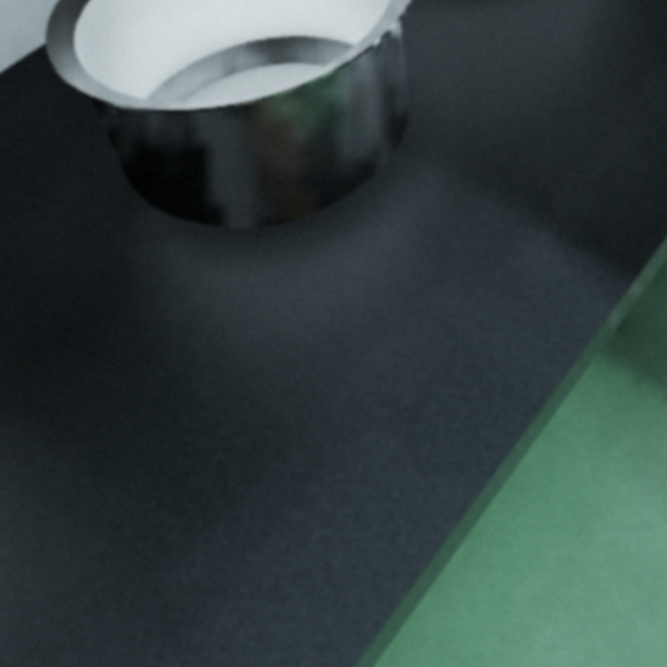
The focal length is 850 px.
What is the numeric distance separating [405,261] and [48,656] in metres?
0.256

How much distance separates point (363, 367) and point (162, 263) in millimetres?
146

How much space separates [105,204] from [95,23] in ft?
0.370

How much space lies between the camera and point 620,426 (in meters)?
0.531

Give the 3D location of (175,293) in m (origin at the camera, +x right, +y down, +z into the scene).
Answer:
(-0.090, -0.024, 0.486)

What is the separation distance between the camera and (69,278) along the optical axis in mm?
506

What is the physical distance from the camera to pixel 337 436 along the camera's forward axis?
416 millimetres

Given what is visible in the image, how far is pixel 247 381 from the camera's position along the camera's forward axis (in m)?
0.442

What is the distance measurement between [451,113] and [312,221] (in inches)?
4.93

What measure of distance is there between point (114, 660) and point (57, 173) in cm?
32.6

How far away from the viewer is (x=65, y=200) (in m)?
0.549

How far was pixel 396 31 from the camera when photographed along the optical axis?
1.513 ft

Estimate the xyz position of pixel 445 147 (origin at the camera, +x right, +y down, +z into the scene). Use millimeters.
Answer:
(71, -119, 525)

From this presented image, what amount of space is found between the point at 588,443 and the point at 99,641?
0.988 feet

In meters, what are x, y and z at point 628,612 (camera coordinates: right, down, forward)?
(0.155, 0.144, 0.469)

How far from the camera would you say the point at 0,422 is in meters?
0.451

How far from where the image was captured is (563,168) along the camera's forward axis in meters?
0.499

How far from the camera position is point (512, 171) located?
503 mm
